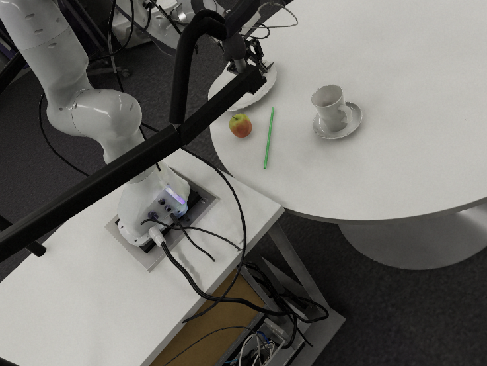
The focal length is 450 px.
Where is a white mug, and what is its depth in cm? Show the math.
Position in the image: (333, 114)
Edge pixels: (322, 86), (343, 128)
Apparent size = √((343 - 322)² + (128 - 86)²) = 47 px
Real size ≈ 12.8 cm
Distance = focal length · real size / apparent size = 450 · 12.8 / 47 = 122.6 cm
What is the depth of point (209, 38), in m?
1.28
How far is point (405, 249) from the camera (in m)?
1.75
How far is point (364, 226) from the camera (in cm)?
187.8
